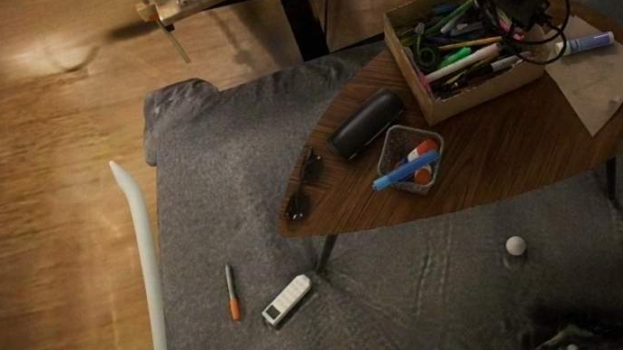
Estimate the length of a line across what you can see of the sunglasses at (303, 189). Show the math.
Actual size ≈ 13.2 cm
Opposite edges: (292, 220), (316, 154)
Size in pixels = √((316 − 292)² + (220 − 154)²) = 70 px
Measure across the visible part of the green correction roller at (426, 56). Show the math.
Actual size ≈ 5.7 cm
Opposite edges: (426, 39), (426, 70)
Size in pixels = 70 − 39 = 31 px
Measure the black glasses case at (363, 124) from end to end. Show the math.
Actual size ≈ 16.0 cm
Opposite edges: (333, 152), (397, 94)
Size in pixels = √((397 − 333)² + (152 − 94)²) = 86 px
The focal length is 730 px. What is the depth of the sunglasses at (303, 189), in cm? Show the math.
Depth = focal length × actual size / size in pixels = 730 × 13.2 / 70 = 137.7 cm
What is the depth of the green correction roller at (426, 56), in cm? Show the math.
Depth = focal length × actual size / size in pixels = 730 × 5.7 / 31 = 134.2 cm
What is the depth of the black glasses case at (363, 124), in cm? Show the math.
Depth = focal length × actual size / size in pixels = 730 × 16.0 / 86 = 135.8 cm
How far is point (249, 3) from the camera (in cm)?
262.6
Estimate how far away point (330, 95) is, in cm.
192.8
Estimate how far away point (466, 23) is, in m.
1.351
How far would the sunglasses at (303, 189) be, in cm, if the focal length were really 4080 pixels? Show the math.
Depth = focal length × actual size / size in pixels = 4080 × 13.2 / 70 = 769.4 cm
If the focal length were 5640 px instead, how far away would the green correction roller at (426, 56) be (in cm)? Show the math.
Depth = focal length × actual size / size in pixels = 5640 × 5.7 / 31 = 1037.0 cm
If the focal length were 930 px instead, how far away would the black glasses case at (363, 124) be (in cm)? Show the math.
Depth = focal length × actual size / size in pixels = 930 × 16.0 / 86 = 173.0 cm
